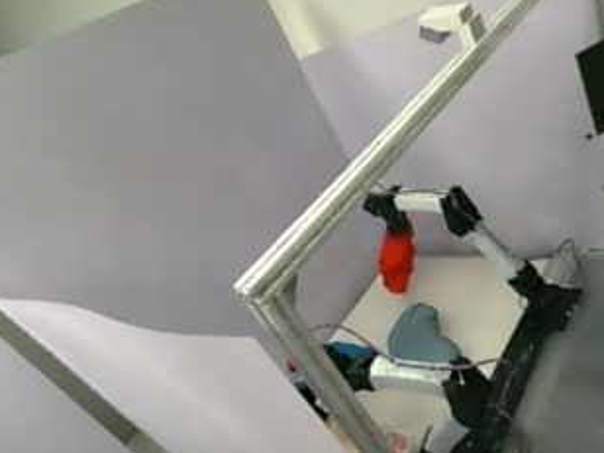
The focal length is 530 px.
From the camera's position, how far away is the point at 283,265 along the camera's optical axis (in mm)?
585

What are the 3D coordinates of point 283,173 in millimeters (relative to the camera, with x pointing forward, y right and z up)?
(1916, -50, 176)

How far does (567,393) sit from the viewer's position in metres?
1.270

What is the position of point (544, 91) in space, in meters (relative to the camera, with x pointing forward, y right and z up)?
(1.508, 0.711, 0.389)

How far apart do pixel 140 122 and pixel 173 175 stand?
16.7cm

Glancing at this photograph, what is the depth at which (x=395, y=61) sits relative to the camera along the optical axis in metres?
1.750

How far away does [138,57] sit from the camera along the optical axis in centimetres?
159.3

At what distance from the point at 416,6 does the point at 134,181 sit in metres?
0.992

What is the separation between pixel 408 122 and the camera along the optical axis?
0.717 metres

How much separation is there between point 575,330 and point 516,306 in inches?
9.02

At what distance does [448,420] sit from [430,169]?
1.066 meters

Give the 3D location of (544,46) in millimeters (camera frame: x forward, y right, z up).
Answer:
(1448, 678, 494)

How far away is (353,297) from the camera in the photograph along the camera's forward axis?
84.28 inches

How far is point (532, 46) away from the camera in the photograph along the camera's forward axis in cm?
146.6

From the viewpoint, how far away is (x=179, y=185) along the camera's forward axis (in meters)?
1.658

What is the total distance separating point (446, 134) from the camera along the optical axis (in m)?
1.792
